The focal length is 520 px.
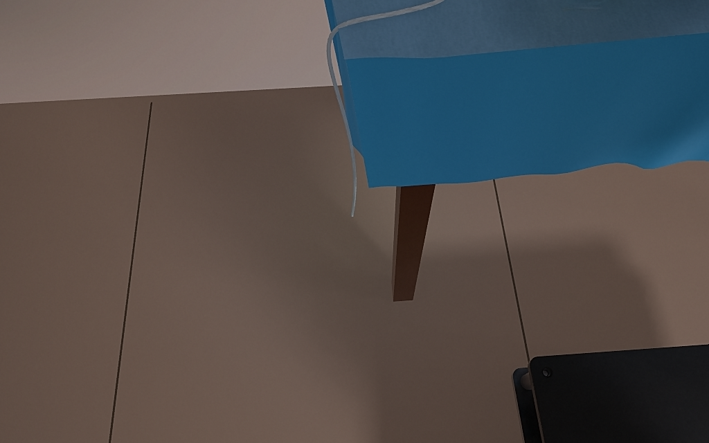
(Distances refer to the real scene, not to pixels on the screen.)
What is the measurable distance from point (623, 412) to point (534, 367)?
0.11m

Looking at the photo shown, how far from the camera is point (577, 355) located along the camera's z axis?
0.62m

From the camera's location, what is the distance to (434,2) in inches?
14.71

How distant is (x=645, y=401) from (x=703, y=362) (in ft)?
0.29

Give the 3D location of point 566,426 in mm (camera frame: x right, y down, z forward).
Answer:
(241, 233, 593)

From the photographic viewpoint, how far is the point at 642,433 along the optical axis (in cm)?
58.6

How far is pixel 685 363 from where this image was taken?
0.61 m

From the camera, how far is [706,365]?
0.61 meters

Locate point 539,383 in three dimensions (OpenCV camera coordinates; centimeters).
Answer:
(21.8, 19.1, 61.4)

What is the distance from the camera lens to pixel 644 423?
0.59 meters

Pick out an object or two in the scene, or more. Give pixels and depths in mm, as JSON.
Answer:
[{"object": "charging cable", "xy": [329, 39], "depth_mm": 369}]

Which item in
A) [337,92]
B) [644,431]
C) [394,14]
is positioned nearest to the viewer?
[394,14]

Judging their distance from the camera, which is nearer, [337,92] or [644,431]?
[337,92]

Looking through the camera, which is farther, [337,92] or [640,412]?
[640,412]

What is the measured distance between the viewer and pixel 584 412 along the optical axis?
0.60 meters

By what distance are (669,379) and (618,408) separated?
0.236ft

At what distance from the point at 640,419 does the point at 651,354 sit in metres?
0.08

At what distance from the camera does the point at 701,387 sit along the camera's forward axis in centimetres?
60.2
